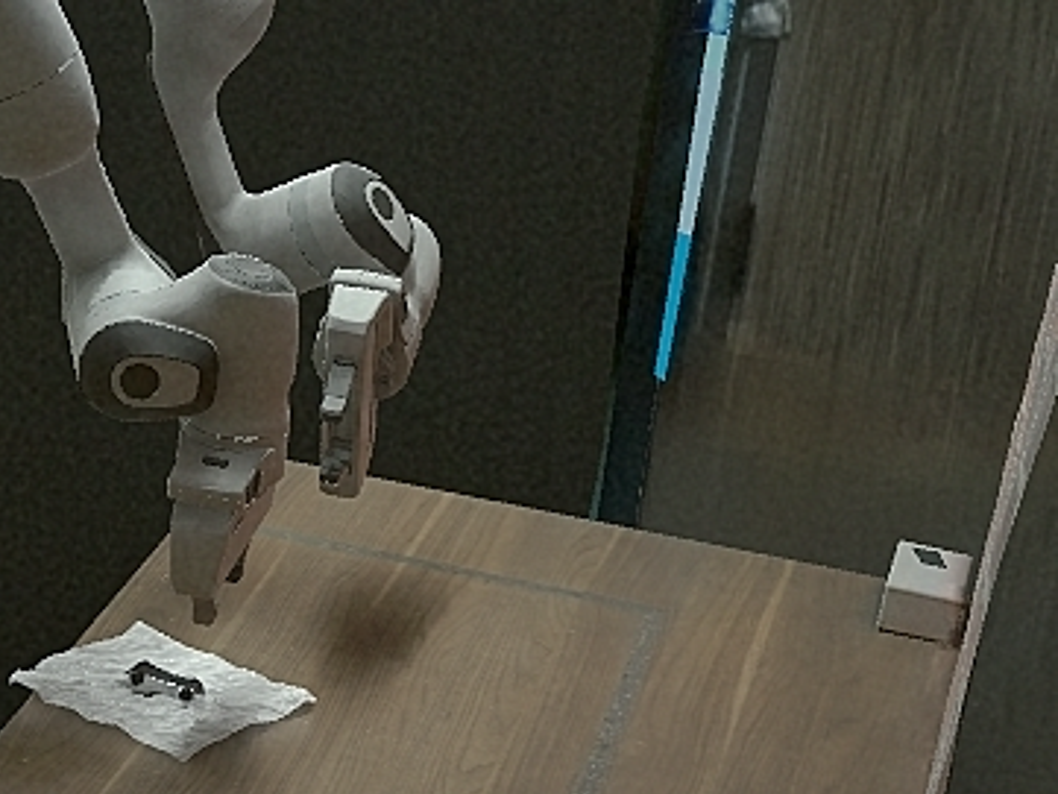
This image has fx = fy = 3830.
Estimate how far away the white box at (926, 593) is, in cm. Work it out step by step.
Real span ≈ 7.4 cm
Edges: (885, 584), (964, 602)
Apparent span = sqrt((964 - 885)^2 + (602 - 584)^2) = 81 px
Distance = focal length * real span / apparent span = 3830 * 7.4 / 81 = 349.9 cm
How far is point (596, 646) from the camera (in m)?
3.479
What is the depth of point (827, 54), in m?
4.688
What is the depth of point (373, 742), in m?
3.211
